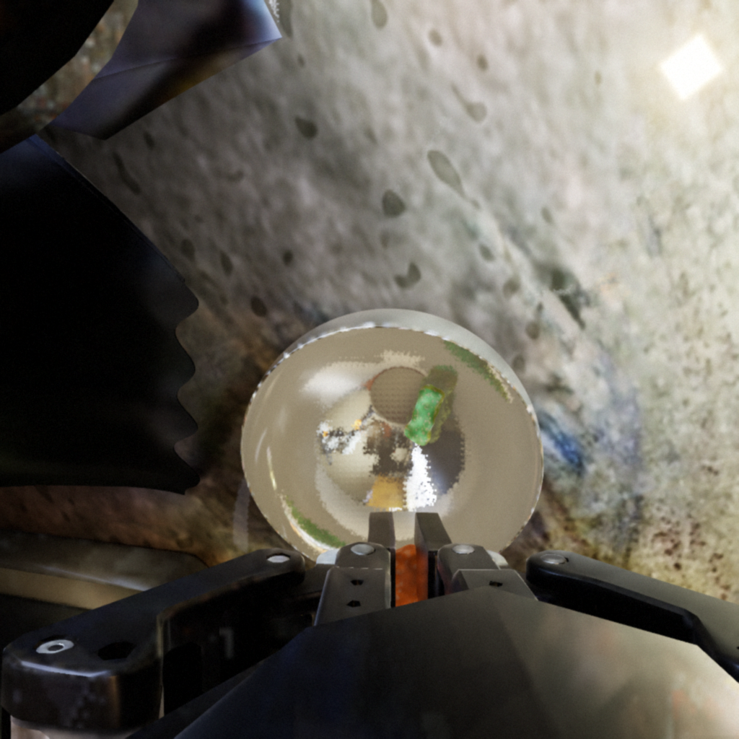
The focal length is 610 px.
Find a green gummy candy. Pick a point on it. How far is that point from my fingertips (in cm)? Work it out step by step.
Where the fingertips would meet: at (402, 545), depth: about 18.0 cm
Green gummy candy: at (426, 411), depth: about 29.0 cm
Forward = object depth - fingertip depth = 29.0 - 18.0 = 11.0 cm
Right of the fingertips: about 1.7 cm
Down from the fingertips: about -3.2 cm
Total distance = sqrt(forward^2 + right^2 + down^2) = sqrt(11.0^2 + 1.7^2 + (-3.2)^2) = 11.6 cm
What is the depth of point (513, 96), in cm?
24.1
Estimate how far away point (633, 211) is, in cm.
25.2
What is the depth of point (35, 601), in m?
0.35
